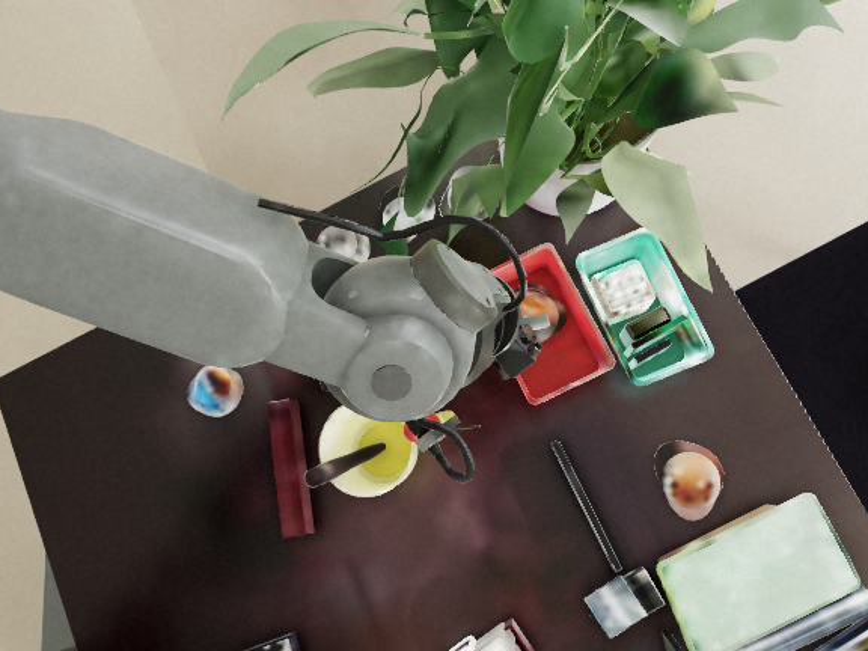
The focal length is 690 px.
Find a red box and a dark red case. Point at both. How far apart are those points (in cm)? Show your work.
Red box: at (562, 360), depth: about 74.6 cm
Dark red case: at (302, 511), depth: about 72.6 cm
Offset across the image: about 32.1 cm
Depth offset = 74.6 - 72.6 = 2.0 cm
Distance = sqrt(offset across the image^2 + depth offset^2) = sqrt(32.1^2 + 2.0^2) = 32.2 cm
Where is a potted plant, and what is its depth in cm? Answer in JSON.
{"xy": [553, 107], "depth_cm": 50.8}
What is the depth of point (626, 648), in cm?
68.2
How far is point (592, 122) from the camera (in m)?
0.62
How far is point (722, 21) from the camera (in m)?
0.50
